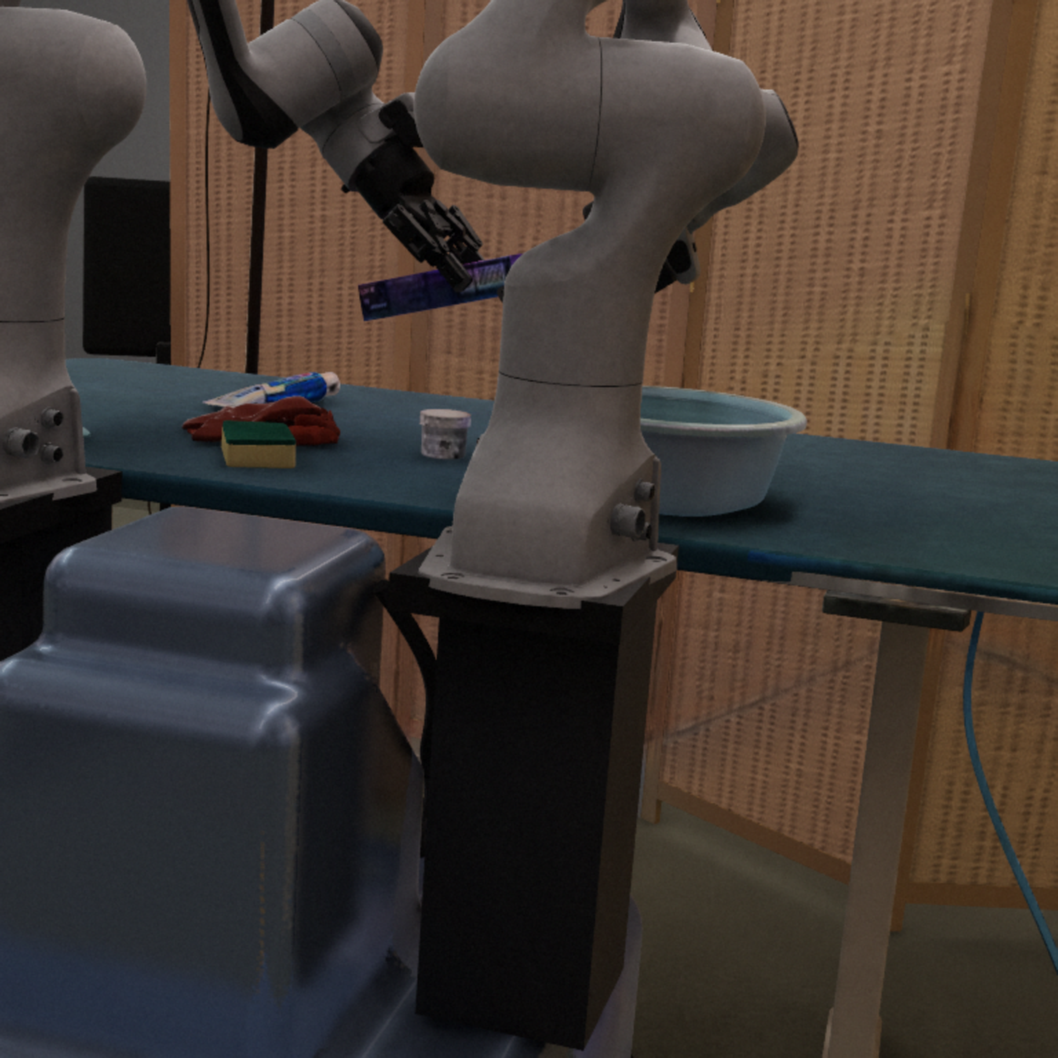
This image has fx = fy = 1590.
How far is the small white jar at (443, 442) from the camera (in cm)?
173.1
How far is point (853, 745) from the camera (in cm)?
244.0
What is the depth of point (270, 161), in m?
2.85
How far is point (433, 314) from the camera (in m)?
2.79
